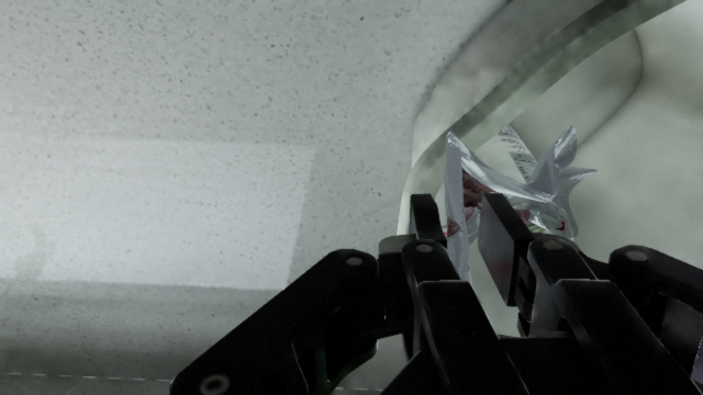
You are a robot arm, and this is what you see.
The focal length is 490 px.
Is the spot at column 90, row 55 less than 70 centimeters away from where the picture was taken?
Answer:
Yes.
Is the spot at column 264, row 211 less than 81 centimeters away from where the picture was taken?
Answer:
Yes.
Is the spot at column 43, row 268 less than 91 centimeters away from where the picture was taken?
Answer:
Yes.
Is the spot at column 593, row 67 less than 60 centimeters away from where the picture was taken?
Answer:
Yes.
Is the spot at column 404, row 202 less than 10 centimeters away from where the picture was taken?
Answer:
No.
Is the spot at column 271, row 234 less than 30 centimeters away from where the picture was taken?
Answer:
No.
